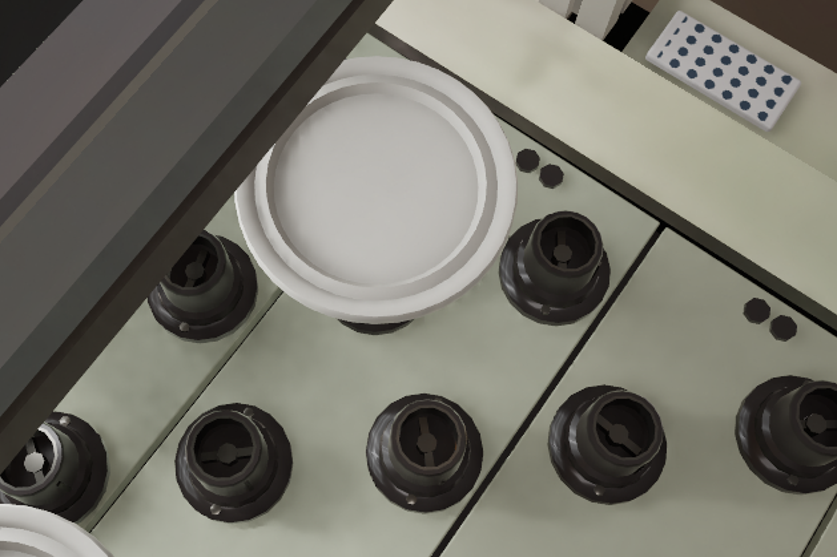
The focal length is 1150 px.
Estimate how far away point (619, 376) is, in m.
0.607
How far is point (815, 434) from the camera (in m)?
0.564
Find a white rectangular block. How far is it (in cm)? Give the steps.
Position in the image: (691, 61)
Edge pixels: (661, 33), (785, 107)
Size in the image = √((785 − 661)² + (107 − 33)²) = 144 px
True size ≈ 8.1 cm
Depth = focal length × true size / size in the image = 1150 × 8.1 / 144 = 64.7 cm
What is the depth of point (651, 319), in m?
0.618
